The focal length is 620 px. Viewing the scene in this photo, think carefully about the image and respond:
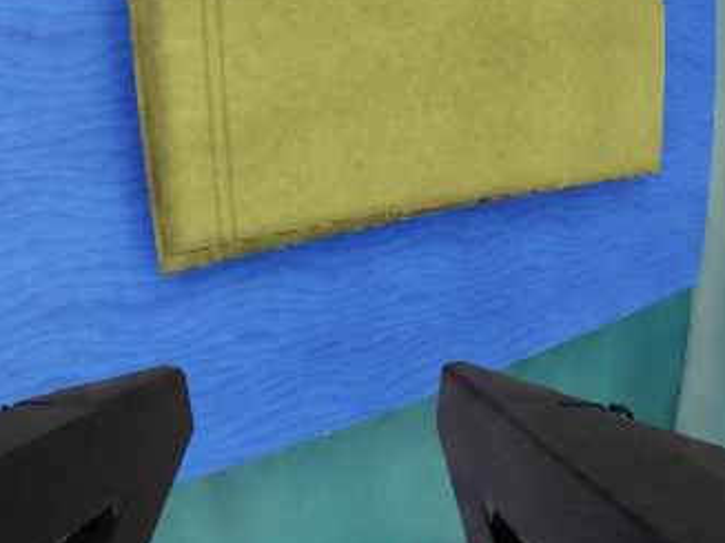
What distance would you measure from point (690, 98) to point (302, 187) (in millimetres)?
254

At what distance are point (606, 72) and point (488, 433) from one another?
0.221m

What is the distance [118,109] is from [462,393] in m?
0.132

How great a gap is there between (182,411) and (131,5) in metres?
0.111

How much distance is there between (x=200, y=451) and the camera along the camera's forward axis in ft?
0.658

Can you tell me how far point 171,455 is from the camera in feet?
0.259

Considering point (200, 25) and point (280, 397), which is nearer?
point (200, 25)

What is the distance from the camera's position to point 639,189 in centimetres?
30.1

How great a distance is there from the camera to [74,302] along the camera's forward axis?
166mm

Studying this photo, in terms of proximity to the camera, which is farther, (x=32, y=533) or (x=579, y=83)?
(x=579, y=83)

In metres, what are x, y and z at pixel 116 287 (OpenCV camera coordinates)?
(-0.072, 0.004, 0.172)

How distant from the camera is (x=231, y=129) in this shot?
163 millimetres

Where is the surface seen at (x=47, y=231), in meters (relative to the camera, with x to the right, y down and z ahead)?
(-0.087, -0.011, 0.157)

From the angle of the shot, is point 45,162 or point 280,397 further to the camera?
point 280,397

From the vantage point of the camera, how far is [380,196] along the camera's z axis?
0.195 meters

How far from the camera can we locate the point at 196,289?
0.186 meters

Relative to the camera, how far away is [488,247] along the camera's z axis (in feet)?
0.818

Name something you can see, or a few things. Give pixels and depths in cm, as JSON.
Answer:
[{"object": "cloth", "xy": [411, 14], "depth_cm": 18.2}]
